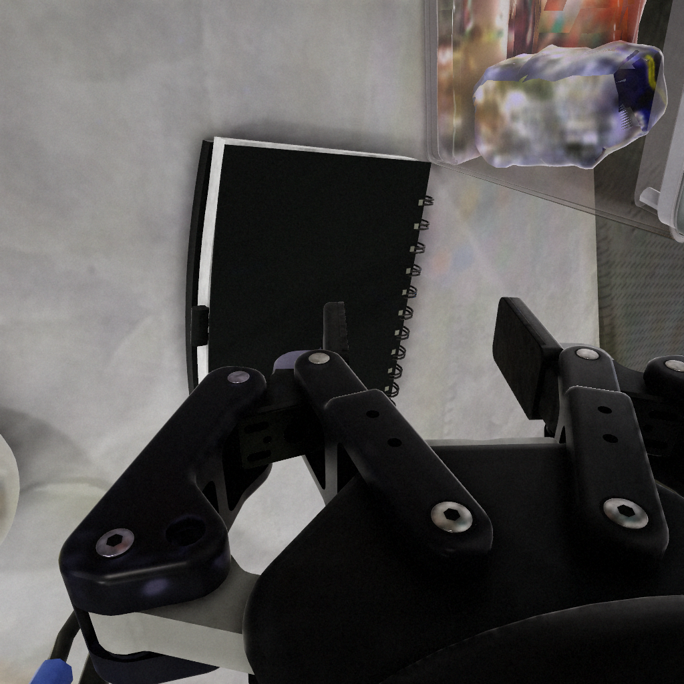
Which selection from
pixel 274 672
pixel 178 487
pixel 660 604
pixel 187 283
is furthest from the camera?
pixel 187 283

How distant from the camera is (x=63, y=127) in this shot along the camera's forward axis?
0.210 m

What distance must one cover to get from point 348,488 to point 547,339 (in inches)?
2.96

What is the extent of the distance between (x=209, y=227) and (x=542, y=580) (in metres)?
0.213

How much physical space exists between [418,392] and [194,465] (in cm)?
34.4

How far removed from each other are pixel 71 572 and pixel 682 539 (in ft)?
0.293

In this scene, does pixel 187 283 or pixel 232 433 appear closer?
pixel 232 433

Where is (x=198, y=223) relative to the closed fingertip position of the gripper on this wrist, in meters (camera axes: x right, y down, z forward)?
(-0.092, -0.049, 0.076)

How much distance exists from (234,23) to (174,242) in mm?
99

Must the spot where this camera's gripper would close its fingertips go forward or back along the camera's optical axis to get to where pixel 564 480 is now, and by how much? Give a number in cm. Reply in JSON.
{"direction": "back", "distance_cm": 8.2}

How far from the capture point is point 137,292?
0.255 metres

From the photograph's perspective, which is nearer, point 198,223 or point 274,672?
point 274,672

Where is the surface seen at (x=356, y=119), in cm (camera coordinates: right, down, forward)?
(0.8, -12.0, 29.0)

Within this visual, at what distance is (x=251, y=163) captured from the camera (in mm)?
239

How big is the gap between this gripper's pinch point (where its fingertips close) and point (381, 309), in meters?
0.156

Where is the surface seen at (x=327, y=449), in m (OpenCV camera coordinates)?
(-0.003, 0.022, 0.109)

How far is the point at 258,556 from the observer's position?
388mm

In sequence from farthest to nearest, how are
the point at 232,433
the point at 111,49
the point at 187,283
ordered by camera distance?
1. the point at 187,283
2. the point at 111,49
3. the point at 232,433

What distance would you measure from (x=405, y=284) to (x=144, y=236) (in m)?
0.157

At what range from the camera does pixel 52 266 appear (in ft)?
0.748

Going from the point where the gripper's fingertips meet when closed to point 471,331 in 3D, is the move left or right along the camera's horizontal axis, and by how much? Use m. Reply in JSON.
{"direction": "right", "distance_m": 0.081}

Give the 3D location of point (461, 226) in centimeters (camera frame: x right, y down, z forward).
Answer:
(8.5, -8.1, 37.8)

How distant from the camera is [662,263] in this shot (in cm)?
76.5

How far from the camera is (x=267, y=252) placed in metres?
0.262

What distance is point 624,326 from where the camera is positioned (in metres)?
0.770

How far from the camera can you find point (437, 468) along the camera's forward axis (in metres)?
0.085
